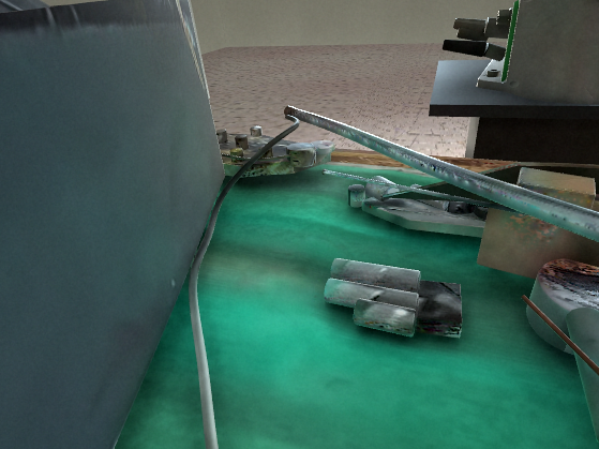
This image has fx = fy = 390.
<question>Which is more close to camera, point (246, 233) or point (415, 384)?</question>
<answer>Point (415, 384)</answer>
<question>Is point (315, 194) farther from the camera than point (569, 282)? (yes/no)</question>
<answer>Yes</answer>
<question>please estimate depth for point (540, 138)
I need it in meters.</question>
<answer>0.416 m</answer>
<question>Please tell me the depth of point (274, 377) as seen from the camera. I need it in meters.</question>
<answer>0.155 m</answer>
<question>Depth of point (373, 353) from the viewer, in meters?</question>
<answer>0.162 m</answer>
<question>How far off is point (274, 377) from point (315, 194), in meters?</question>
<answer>0.148 m</answer>
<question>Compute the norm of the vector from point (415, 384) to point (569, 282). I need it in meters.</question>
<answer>0.073 m</answer>
